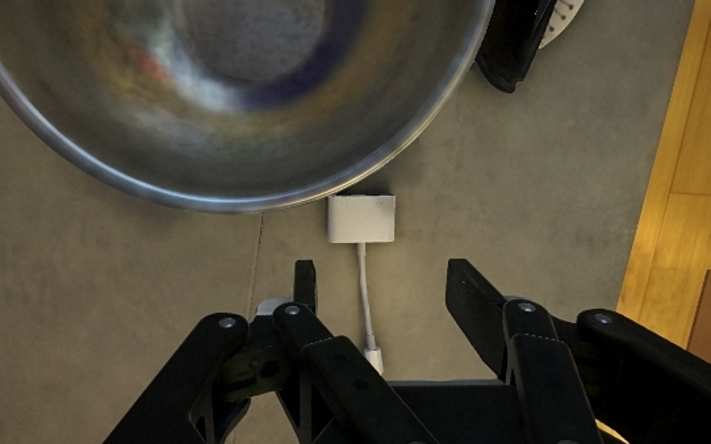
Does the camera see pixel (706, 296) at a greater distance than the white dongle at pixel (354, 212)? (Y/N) Y
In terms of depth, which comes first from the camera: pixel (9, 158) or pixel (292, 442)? Pixel (9, 158)
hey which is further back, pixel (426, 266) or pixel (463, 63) Pixel (426, 266)
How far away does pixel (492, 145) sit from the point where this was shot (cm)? 23.6 centimeters
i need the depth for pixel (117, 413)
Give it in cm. 23.9 centimeters
